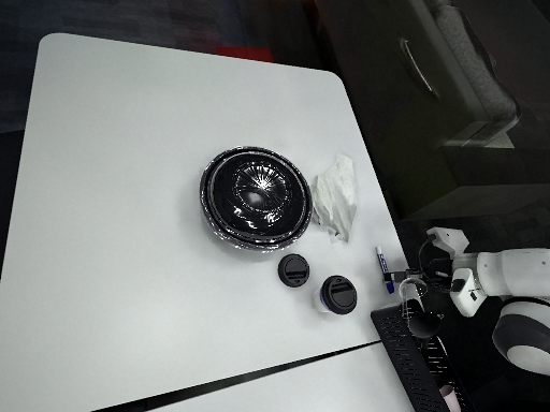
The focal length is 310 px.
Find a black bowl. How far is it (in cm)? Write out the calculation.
Location: (254, 177)
Endpoints: (197, 198), (312, 198)
Span in the image = 312 - 197 = 115 px
True span ~ 26.6 cm
Distance = focal length * true span / span in the image = 310 * 26.6 / 115 = 71.7 cm
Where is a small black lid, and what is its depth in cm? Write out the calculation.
Location: (291, 271)
Endpoints: (293, 253), (293, 287)
Span in the image = 287 - 253 = 34 px
True span ~ 7.9 cm
Distance = focal length * true span / span in the image = 310 * 7.9 / 34 = 72.0 cm
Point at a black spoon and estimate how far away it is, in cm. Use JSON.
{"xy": [418, 326], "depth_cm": 57.4}
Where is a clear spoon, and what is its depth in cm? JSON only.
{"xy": [411, 287], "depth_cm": 60.0}
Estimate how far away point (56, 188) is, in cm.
65.2
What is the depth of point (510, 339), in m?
0.535
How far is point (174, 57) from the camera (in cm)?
91.0
